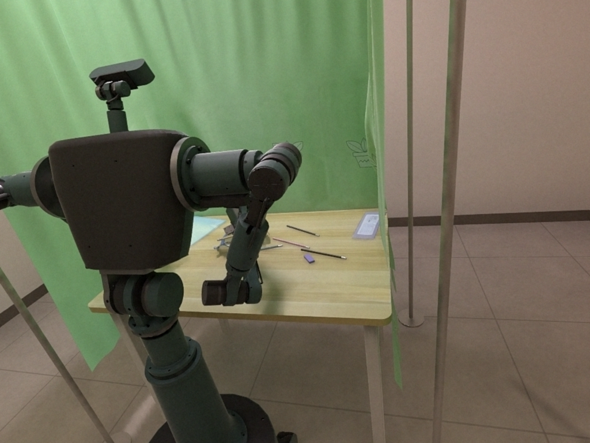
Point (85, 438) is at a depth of 4.9 ft.
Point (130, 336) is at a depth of 4.0 ft.
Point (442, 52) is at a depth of 7.1 ft.
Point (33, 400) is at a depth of 5.7 ft.
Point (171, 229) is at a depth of 2.4 ft.
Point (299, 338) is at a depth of 6.0 ft.
